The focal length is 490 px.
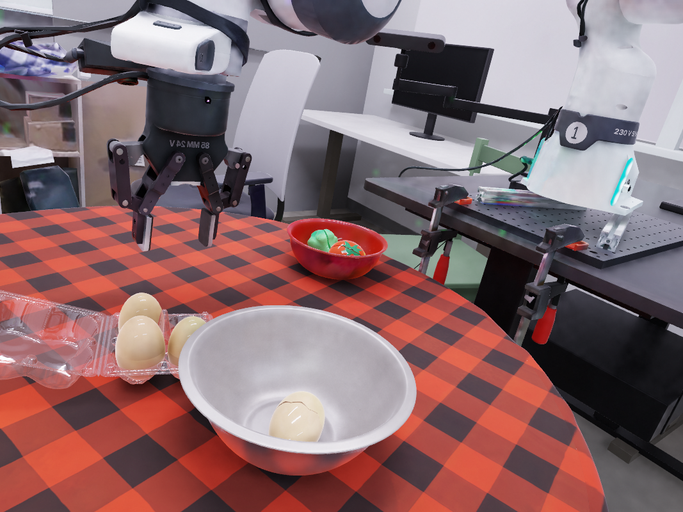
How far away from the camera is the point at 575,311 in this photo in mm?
1523

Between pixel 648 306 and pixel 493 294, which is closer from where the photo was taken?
pixel 648 306

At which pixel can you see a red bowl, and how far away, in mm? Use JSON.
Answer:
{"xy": [369, 241], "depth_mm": 826}

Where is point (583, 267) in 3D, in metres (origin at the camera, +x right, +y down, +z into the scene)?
(0.333, 0.016, 0.691)

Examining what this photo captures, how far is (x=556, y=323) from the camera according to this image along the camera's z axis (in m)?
1.416

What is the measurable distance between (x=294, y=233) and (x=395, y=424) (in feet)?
1.568

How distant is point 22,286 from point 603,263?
2.502 ft

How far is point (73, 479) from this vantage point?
1.153 ft

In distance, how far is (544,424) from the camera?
1.690 ft

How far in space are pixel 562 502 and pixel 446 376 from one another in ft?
0.569

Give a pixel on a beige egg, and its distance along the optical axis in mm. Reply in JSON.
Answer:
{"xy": [140, 349], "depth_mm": 430}

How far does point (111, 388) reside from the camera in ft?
1.463

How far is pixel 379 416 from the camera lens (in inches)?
16.74

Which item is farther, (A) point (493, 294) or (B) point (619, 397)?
(B) point (619, 397)

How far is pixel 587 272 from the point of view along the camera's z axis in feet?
2.209

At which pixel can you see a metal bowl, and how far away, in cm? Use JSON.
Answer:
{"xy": [374, 382], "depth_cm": 45.7}

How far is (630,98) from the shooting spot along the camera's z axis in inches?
29.68

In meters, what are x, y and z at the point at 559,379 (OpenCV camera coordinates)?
(0.567, 0.321, 1.302)

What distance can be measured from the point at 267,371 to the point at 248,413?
0.158 feet

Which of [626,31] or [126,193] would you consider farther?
[626,31]
